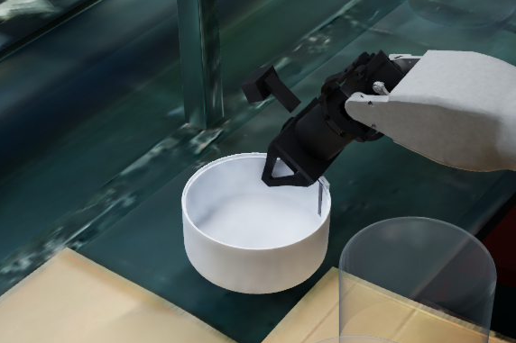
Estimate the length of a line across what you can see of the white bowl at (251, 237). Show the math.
Physical span ≈ 16.4 cm
Edge pixels: (183, 223), (329, 223)
Span in the image = 329 - 183 = 146 px
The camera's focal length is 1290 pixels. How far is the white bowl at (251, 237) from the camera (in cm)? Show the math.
Depth = focal length × physical span / span in the image = 1290 × 16.4 / 146 = 144.9 cm
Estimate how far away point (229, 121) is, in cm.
182.0
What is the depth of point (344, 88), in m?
1.39
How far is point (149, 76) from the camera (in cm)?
194.5
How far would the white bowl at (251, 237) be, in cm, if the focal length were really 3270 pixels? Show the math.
Depth = focal length × physical span / span in the image = 3270 × 16.4 / 146 = 367.3 cm
